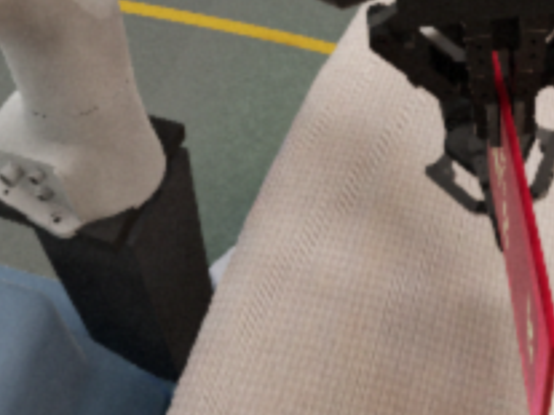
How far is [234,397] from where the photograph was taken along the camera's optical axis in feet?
2.031

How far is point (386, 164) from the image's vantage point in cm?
77.9

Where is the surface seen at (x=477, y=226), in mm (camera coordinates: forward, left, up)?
(728, -214, -18)

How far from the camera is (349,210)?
74.1 cm

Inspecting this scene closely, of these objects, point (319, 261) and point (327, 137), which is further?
point (327, 137)

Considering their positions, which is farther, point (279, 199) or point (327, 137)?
point (327, 137)

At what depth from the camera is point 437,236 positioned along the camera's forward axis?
0.720m

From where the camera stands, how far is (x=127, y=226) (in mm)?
721

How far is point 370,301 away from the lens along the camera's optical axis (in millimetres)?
675

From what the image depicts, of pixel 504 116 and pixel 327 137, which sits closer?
pixel 504 116

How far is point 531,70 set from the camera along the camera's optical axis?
0.316 meters

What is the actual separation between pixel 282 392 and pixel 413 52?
39.1 cm

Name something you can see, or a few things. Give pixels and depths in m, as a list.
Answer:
- red certificate booklet [547,408]: 0.317 m

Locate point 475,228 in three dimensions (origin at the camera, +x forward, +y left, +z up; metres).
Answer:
(0.726, -0.211, -0.021)

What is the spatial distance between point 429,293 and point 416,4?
0.499 meters

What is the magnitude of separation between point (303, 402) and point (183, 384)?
0.113 metres

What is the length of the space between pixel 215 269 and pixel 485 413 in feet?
3.040

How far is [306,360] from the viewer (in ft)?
2.098
